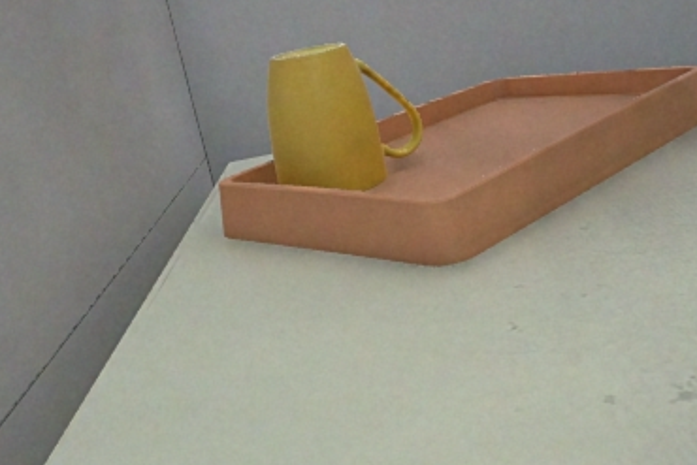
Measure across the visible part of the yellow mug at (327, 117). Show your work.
Real size ~ 11.7 cm
Endpoints: (267, 117), (419, 117)
Size in pixels = 419 - 267 = 152 px
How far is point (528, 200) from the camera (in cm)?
58.2
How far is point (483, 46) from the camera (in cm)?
102.5
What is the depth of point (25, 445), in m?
0.474
